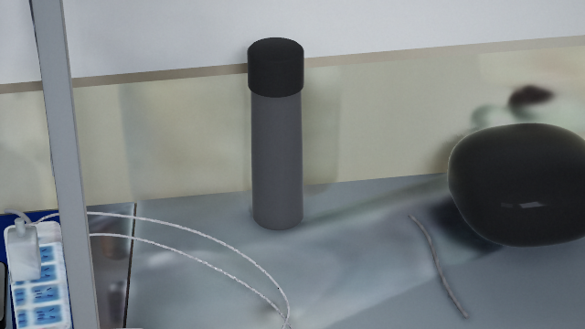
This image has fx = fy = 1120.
Tell me how far it is between the charger seen at (20, 269) and the black rounded container seen at (526, 178).
(a) 0.67 metres
(b) 0.32 metres
(a)
the camera and the black rounded container seen at (526, 178) less than 0.7 metres apart?
(a) No
(b) Yes
(a)
Let me know the depth of the dark flask seen at (265, 82).
(a) 2.16 metres
(b) 1.01 metres
(c) 1.48 metres
(c)
Looking at this photo, what's the depth of the charger seen at (20, 269)?
(a) 0.37 metres
(b) 1.42 metres
(c) 0.73 metres
(b)
